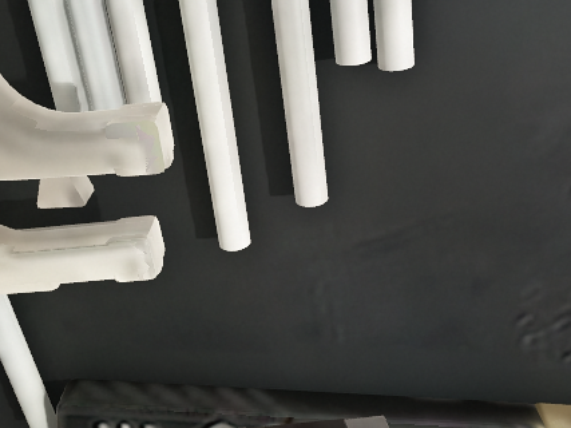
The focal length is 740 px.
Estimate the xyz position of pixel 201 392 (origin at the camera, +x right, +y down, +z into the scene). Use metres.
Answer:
(-0.029, 0.062, 0.256)

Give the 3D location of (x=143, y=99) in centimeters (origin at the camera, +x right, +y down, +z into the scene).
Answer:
(-3.9, -3.1, 20.1)

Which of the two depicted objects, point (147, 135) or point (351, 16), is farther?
point (351, 16)

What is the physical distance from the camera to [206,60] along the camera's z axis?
195 millimetres

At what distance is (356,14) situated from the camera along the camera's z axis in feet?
0.62

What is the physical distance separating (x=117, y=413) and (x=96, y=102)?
0.11m

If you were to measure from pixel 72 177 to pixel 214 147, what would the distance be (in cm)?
4.6

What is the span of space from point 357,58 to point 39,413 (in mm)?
165

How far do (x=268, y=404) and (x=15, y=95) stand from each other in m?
0.14

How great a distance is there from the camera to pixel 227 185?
8.36 inches

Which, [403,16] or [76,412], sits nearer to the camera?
[403,16]

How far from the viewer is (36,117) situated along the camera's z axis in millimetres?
167

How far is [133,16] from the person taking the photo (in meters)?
0.19

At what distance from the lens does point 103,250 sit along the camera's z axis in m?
0.20

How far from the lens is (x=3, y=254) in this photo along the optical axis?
0.648 ft

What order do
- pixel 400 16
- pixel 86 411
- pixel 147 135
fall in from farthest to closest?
pixel 86 411 → pixel 400 16 → pixel 147 135

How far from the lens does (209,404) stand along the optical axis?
251mm
